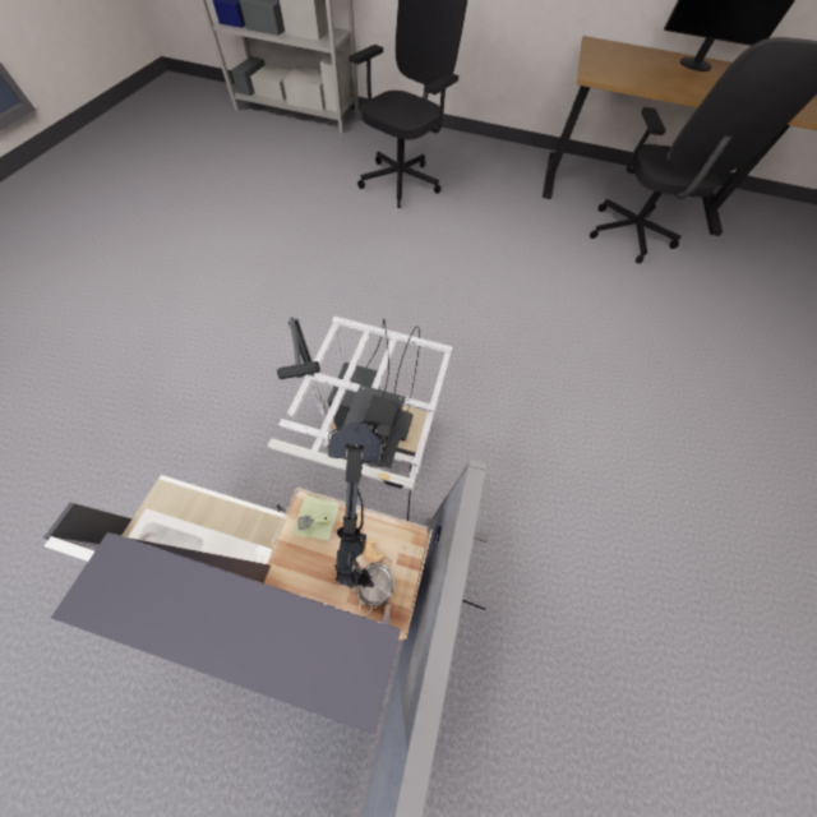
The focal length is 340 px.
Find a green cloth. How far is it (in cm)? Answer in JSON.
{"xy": [315, 506], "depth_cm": 95.9}
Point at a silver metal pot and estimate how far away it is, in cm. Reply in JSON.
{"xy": [387, 582], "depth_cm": 88.6}
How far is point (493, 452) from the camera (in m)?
1.713
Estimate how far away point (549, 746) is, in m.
1.212
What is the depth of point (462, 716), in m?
1.236
